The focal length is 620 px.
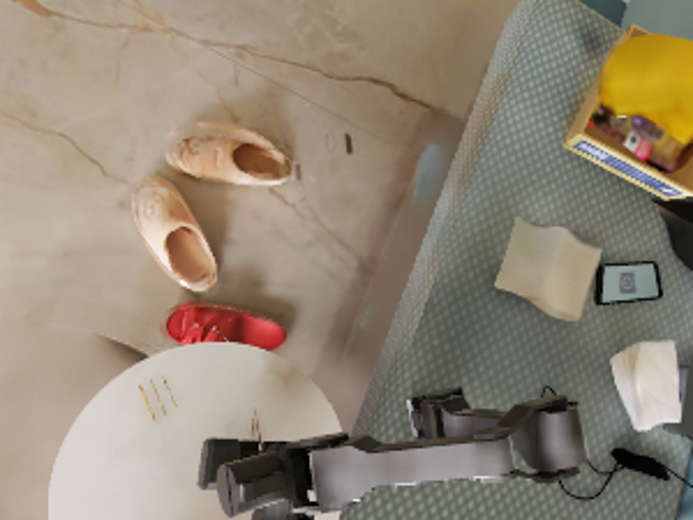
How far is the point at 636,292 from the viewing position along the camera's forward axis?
1.14 m

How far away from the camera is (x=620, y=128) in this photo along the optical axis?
1123mm

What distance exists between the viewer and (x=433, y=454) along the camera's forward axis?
647mm

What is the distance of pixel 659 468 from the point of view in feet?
3.57

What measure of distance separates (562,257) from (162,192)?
825 mm

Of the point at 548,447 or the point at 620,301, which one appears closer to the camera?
the point at 548,447

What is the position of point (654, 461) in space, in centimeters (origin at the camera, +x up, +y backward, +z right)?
(-38.0, -108.9, 58.0)

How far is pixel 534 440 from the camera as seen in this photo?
0.66 meters

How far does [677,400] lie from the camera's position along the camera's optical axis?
1.03m

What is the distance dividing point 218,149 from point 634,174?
86.7 cm

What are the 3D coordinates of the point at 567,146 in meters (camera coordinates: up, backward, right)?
(0.221, -1.155, 0.432)

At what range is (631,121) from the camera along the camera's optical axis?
3.710 feet

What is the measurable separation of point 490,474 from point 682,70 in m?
0.96

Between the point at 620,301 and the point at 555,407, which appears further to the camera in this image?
the point at 620,301

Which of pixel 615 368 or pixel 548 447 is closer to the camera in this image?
pixel 548 447

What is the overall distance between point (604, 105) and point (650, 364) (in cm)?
48.6

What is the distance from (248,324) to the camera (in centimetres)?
139.9
